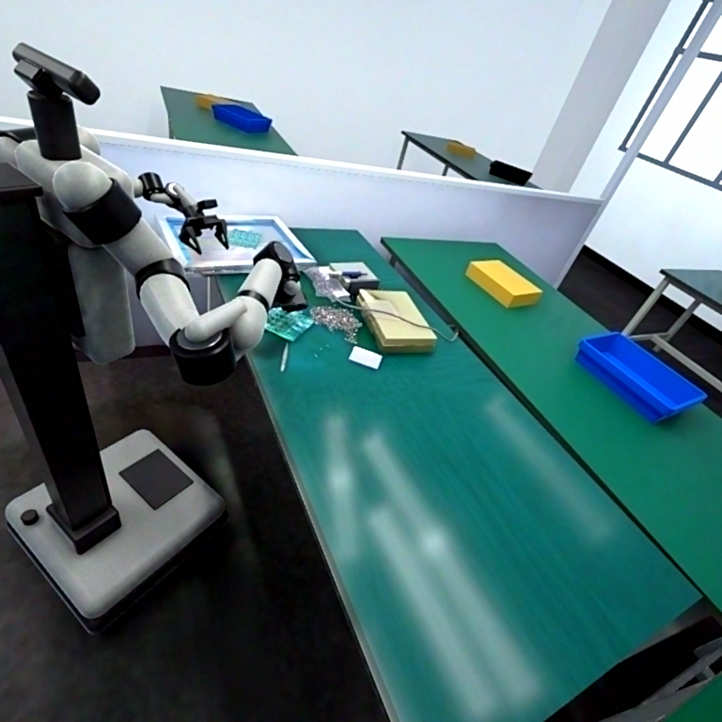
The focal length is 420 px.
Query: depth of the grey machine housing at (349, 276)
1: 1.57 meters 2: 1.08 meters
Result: 1
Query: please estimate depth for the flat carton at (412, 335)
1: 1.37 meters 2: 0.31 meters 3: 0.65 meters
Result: 1
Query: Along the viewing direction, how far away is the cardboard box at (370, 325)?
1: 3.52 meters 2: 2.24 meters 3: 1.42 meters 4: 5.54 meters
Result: 3
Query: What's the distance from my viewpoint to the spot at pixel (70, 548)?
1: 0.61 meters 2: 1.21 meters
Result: 2
